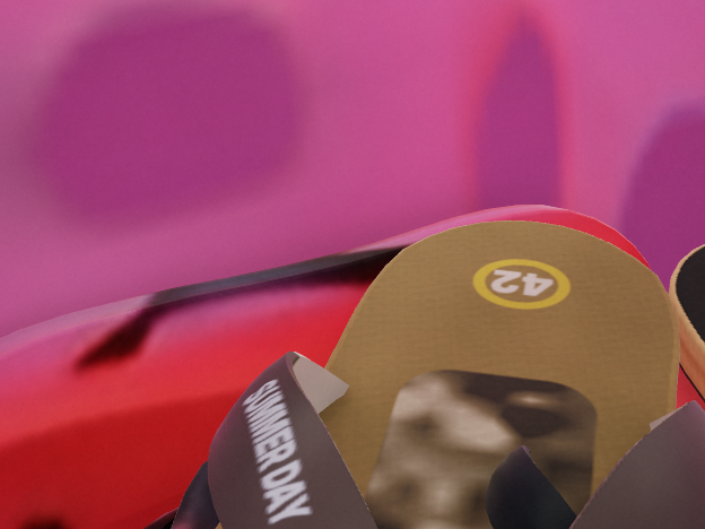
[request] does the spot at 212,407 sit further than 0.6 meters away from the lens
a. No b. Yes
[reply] a.
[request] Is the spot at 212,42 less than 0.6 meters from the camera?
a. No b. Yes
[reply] b.
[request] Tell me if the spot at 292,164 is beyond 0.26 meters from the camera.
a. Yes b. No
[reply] a.
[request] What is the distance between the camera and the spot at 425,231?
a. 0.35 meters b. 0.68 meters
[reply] a.
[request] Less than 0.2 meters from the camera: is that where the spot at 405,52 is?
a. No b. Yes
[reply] a.
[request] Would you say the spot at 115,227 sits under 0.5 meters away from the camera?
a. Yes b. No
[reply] a.
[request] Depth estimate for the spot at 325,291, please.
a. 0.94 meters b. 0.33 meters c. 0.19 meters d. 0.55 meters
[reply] b.
